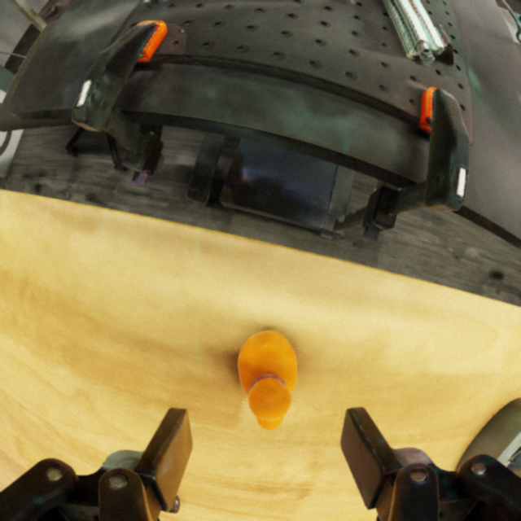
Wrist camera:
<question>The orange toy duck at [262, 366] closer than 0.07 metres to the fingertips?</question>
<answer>Yes.</answer>
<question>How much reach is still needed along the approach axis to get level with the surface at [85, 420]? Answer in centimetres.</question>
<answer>7.2 centimetres.</answer>
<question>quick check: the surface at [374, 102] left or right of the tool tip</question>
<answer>Right.</answer>
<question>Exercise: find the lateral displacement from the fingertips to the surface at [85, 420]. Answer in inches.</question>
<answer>Left 6.4 inches.</answer>
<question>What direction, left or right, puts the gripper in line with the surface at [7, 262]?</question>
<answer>Left.</answer>
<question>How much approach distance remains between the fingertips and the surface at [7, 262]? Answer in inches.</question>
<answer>2.9 inches.</answer>
